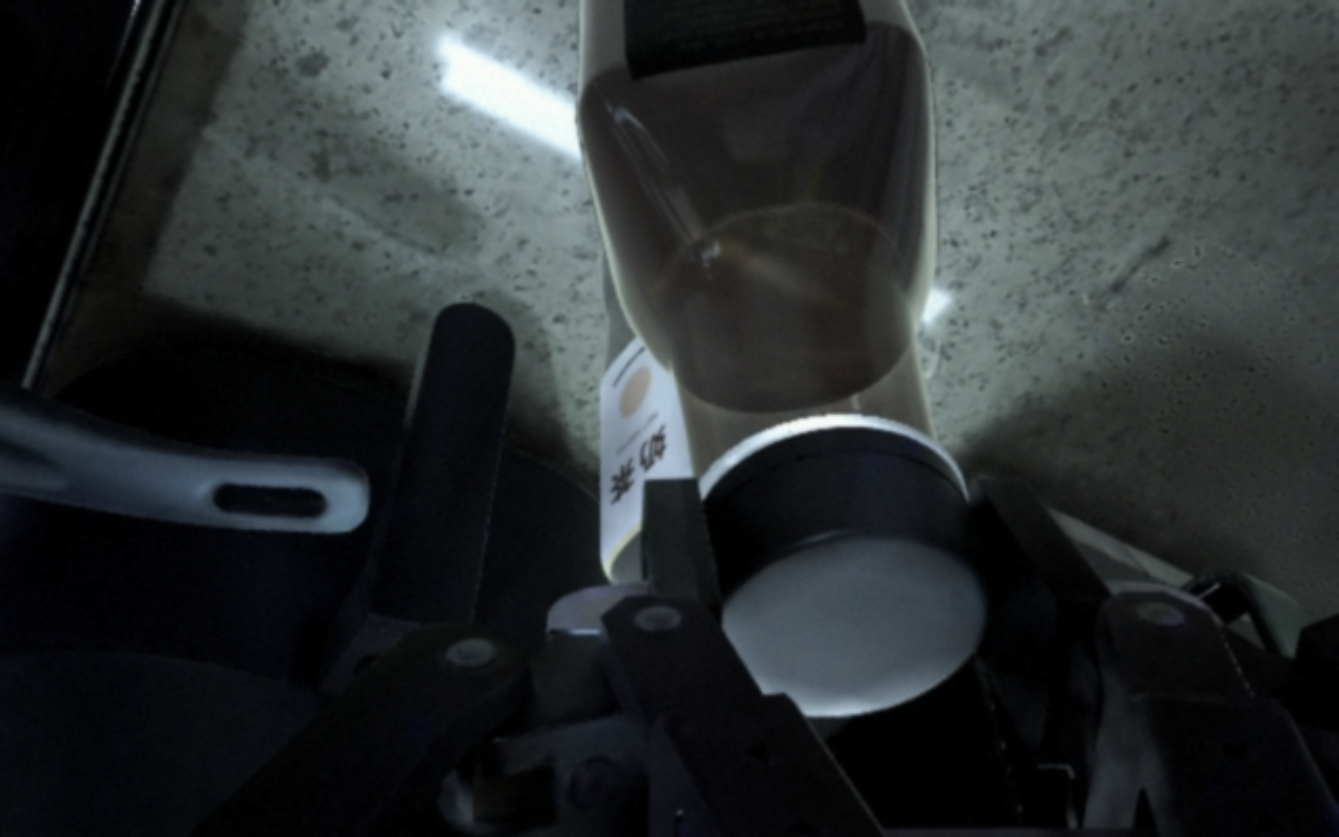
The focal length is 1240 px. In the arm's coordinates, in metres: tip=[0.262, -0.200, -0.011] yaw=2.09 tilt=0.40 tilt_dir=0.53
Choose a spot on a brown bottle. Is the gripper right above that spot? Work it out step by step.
Brown bottle: pixel (760, 283)
Going straight down, the gripper lands at: (786, 315)
Gap right in the image ~ -0.008 m
Gap up in the image ~ 0.018 m
Image right, in the arm's axes = (cos(yaw), sin(yaw)) = (cos(2.09), sin(2.09)) = (-0.496, 0.868)
Image up, in the arm's axes = (-sin(yaw), cos(yaw)) = (-0.868, -0.496)
Move = gap right * image right + gap up * image up = -0.008 * (-0.496, 0.868) + 0.018 * (-0.868, -0.496) = (-0.012, -0.016) m
Target = tip + move = (0.262, -0.200) + (-0.012, -0.016) = (0.250, -0.216) m
Length of the move = sqrt((-0.012)**2 + (-0.016)**2) = 0.02000 m
Lined up (within 0.02 m)? 0.02000 >= 0.02, so no
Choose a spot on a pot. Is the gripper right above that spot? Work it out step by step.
Pot: pixel (84, 467)
Going straight down, the gripper lands at: (786, 315)
Gap right in the image ~ -0.170 m
Gap up in the image ~ -0.112 m
Image right, in the arm's axes = (cos(yaw), sin(yaw)) = (cos(2.09), sin(2.09)) = (-0.496, 0.868)
Image up, in the arm's axes = (-sin(yaw), cos(yaw)) = (-0.868, -0.496)
Move = gap right * image right + gap up * image up = -0.170 * (-0.496, 0.868) + (-0.112) * (-0.868, -0.496) = (0.182, -0.092) m
Target = tip + move = (0.262, -0.200) + (0.182, -0.092) = (0.444, -0.292) m
Length of the move = sqrt(0.182**2 + (-0.092)**2) = 0.204 m
Lined up (within 0.02 m)? 0.204 >= 0.02, so no
